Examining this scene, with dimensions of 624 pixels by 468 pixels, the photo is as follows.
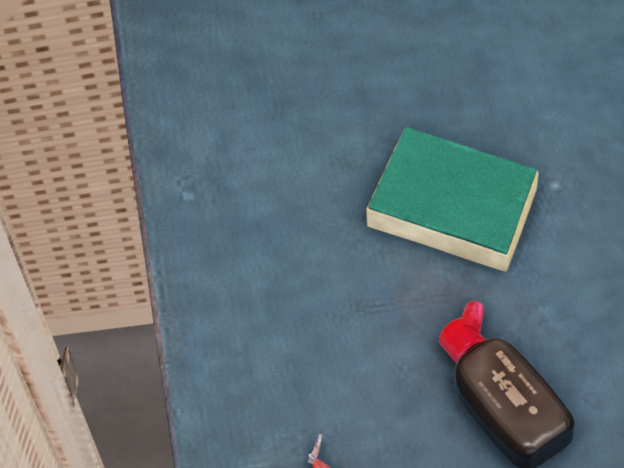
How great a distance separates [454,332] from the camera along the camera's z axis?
4.426 ft

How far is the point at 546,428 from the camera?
51.45 inches

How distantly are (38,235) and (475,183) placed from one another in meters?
0.70

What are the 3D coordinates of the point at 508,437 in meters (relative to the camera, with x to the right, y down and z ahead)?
(0.122, 0.126, 1.310)

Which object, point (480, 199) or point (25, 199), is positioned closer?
point (480, 199)

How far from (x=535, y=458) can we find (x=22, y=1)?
2.023ft

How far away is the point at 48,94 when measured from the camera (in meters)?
1.79

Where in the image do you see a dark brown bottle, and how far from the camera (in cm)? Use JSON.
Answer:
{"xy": [524, 437], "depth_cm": 130.6}

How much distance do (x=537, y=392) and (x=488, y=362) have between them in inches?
1.43

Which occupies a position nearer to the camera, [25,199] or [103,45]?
[103,45]

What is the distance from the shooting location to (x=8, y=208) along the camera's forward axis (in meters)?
1.94

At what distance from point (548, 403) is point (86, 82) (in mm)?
627

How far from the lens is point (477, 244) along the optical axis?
54.40 inches

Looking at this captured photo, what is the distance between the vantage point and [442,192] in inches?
55.08

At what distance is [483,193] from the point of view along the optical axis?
1.40m

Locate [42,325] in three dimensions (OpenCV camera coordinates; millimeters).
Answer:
(-151, 51, 1184)

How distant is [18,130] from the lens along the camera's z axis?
1834mm

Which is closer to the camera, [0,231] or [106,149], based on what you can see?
[0,231]
